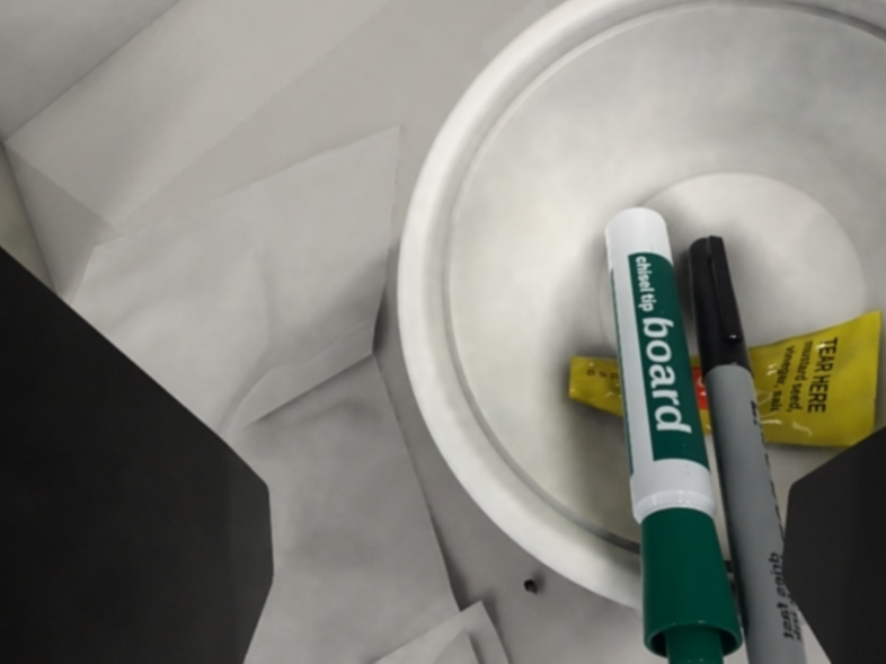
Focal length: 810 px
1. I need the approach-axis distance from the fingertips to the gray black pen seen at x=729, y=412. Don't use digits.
Eighty-nine millimetres.
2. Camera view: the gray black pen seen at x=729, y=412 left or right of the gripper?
Right.
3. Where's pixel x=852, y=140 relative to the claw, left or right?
Right.
